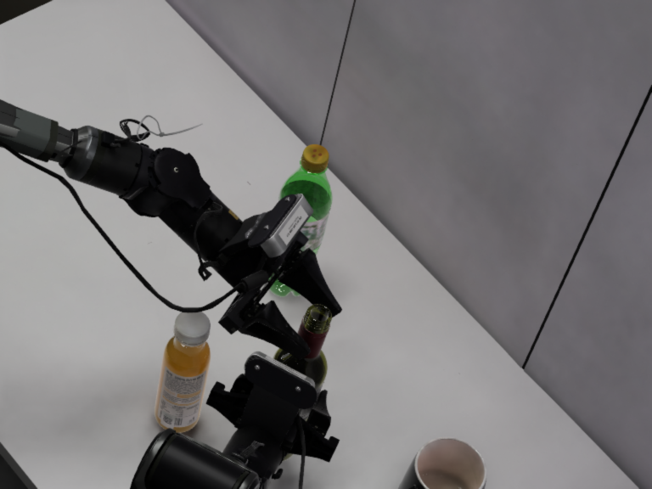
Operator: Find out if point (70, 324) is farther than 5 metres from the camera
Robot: no
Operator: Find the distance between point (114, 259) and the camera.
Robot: about 2.35 metres
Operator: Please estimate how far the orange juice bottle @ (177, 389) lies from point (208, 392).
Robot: about 0.12 metres
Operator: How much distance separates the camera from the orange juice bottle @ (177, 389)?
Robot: about 2.14 metres
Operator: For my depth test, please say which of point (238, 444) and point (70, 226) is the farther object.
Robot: point (70, 226)
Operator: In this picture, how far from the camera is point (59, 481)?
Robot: about 2.16 metres
